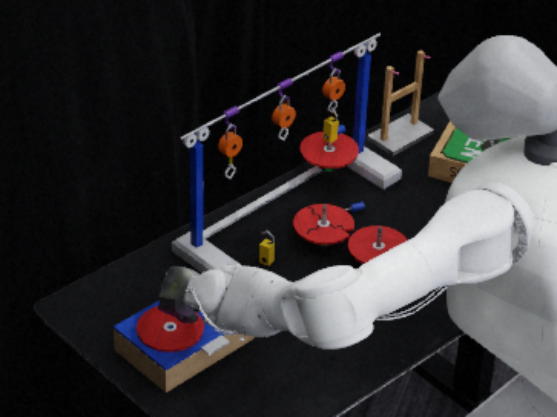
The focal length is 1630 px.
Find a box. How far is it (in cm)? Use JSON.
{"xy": [166, 377], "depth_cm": 296.4}
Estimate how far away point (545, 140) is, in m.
2.753
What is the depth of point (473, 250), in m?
2.643
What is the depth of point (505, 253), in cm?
267.6
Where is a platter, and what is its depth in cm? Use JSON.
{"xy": [350, 149], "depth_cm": 345.7}
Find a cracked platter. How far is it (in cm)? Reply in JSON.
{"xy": [310, 226], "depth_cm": 330.7}
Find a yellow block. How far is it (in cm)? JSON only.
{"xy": [266, 252], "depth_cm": 325.7}
